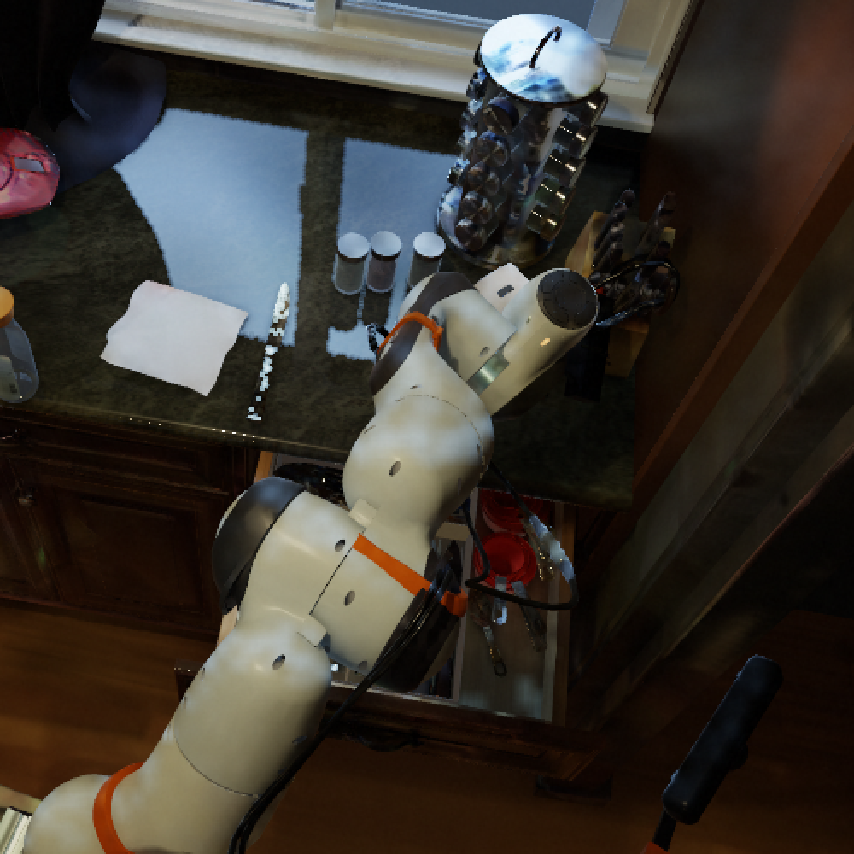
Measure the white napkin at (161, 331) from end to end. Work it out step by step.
Actual span ~ 15.4 cm
Opposite edges: (121, 318), (225, 353)
Span in pixels = sqrt((225 - 121)**2 + (353 - 318)**2) = 110 px
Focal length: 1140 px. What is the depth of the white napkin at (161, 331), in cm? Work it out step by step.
Depth = focal length * actual span / span in pixels = 1140 * 15.4 / 110 = 159.6 cm
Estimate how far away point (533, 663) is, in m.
1.513
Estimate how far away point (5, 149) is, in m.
1.604
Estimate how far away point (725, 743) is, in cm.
100.1
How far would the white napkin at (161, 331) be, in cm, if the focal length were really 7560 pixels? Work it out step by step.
Depth = focal length * actual span / span in pixels = 7560 * 15.4 / 110 = 1058.4 cm
